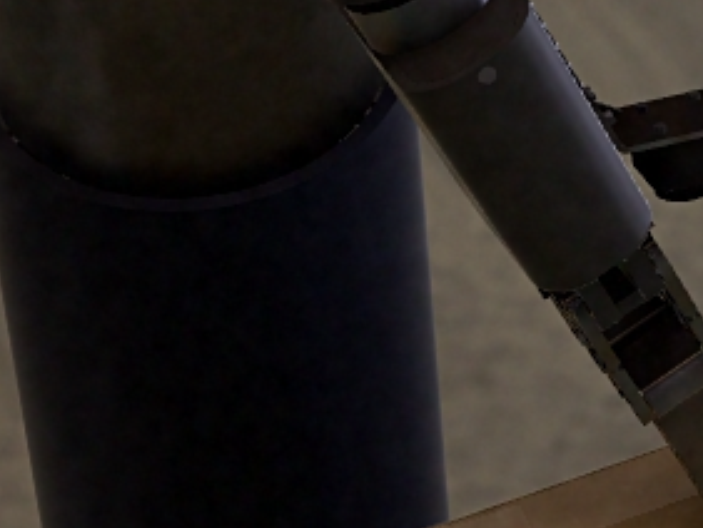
measured depth of the surface at (514, 18) (m)	1.43
distance camera to the surface at (474, 444) (m)	2.96
nearer to lens (the surface at (489, 414) / the surface at (452, 23))	surface at (452, 23)
distance from camera to the surface at (300, 481) (m)	2.12
distance from camera to the surface at (397, 372) (m)	2.12
